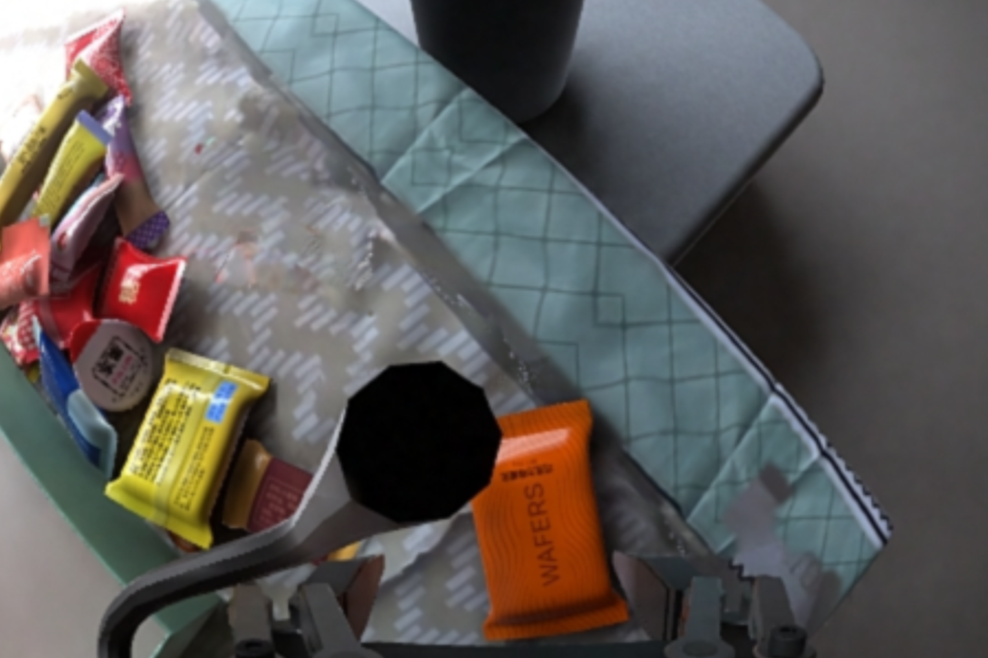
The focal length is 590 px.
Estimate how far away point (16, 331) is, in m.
0.265
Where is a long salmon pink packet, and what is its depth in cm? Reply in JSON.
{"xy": [29, 258], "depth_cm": 24.2}
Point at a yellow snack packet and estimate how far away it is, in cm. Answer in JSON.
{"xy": [194, 406], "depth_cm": 24.9}
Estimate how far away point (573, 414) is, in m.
0.255
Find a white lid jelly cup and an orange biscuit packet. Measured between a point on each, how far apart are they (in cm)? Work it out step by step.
White lid jelly cup: at (106, 344), depth ≈ 25.0 cm
Orange biscuit packet: at (544, 516), depth ≈ 24.2 cm
Gap across the image ≈ 22.4 cm
Depth gap = 25.0 - 24.2 = 0.8 cm
Distance = √(gap across the image² + depth gap²) = √(22.4² + 0.8²) = 22.4 cm
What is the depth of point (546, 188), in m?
0.275
